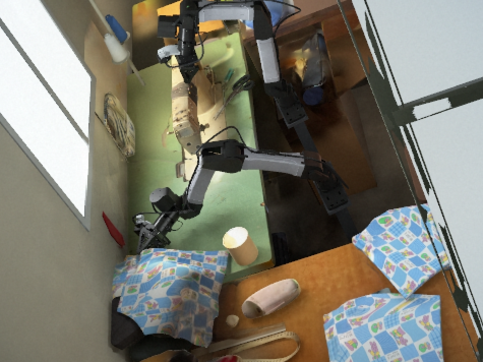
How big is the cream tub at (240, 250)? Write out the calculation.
Physical size ≈ 12.2 cm
Opposite edges: (230, 229), (250, 263)
Size in pixels = √((250 − 230)² + (263 − 229)²) = 39 px
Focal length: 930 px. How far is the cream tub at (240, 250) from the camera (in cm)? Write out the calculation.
Distance = focal length × physical size / size in pixels = 930 × 12.2 / 39 = 290.9 cm
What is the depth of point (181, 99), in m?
3.287
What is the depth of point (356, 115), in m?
4.065
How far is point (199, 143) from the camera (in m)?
3.271
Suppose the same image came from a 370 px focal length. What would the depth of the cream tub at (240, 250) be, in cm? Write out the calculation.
Distance = focal length × physical size / size in pixels = 370 × 12.2 / 39 = 115.7 cm
